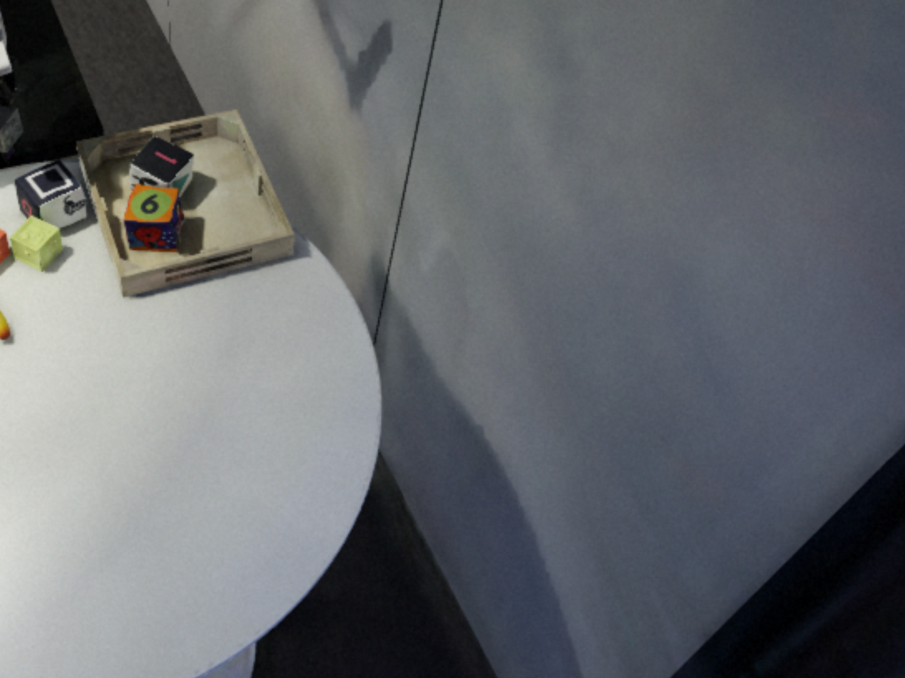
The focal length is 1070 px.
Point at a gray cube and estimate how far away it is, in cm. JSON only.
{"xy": [5, 115], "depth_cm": 167.3}
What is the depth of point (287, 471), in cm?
150.5
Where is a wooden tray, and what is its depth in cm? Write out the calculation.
Position in the image: (242, 224)
Edge pixels: (97, 220), (268, 176)
Size in pixels = √((268 − 97)² + (220 − 176)²) = 177 px
Actual size ≈ 28.4 cm
Distance from the camera = focal length × actual size / size in pixels = 1070 × 28.4 / 177 = 171.7 cm
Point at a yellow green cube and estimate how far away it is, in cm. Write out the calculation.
Position in the image: (40, 241)
Edge pixels: (19, 260), (54, 225)
Size in pixels = √((54 − 19)² + (260 − 225)²) = 49 px
Actual size ≈ 7.9 cm
Distance from the camera = focal length × actual size / size in pixels = 1070 × 7.9 / 49 = 172.5 cm
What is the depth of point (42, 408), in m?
1.525
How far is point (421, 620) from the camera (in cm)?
247.0
